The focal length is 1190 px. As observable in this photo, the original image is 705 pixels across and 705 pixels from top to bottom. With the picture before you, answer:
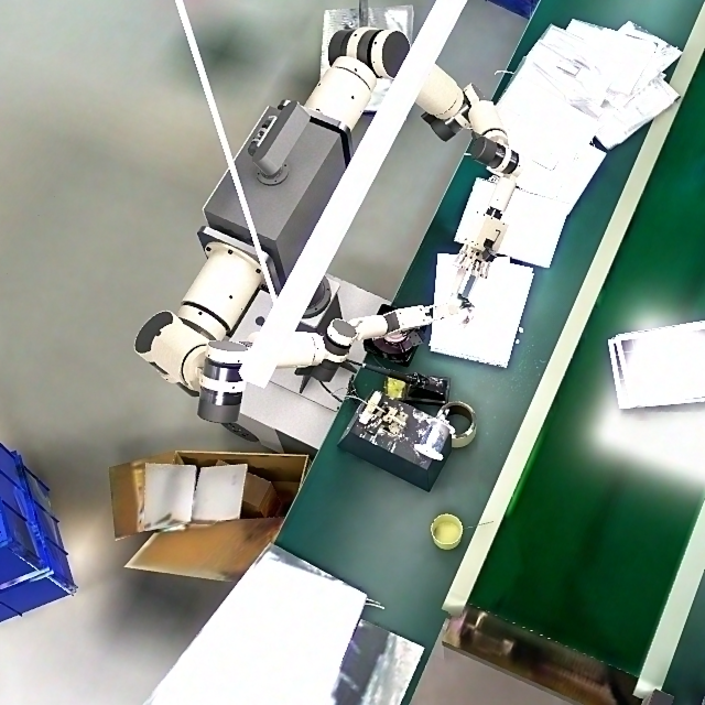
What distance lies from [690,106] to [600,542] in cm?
121.2

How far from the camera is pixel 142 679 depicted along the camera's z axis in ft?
11.03

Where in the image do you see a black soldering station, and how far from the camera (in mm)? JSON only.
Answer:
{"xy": [357, 440], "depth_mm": 2657}

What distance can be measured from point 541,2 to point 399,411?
1.33 m

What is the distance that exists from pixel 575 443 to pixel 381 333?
2.223ft

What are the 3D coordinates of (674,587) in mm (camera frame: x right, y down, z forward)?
(707, 516, 2603)

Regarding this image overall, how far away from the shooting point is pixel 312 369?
2.32 m

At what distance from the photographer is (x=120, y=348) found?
3791 mm

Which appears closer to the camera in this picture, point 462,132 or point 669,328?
point 669,328

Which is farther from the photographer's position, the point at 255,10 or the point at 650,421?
the point at 255,10

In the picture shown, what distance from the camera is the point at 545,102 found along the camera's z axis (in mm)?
3071

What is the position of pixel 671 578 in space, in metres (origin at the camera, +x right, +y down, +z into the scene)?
(0.708, 0.502, 2.632)

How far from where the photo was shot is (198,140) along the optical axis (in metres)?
4.09

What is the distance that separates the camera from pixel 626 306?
9.537 ft

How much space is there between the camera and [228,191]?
8.127 feet

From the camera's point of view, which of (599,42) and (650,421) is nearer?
(650,421)

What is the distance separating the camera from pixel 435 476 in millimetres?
2717

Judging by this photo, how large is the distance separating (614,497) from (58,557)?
5.348ft
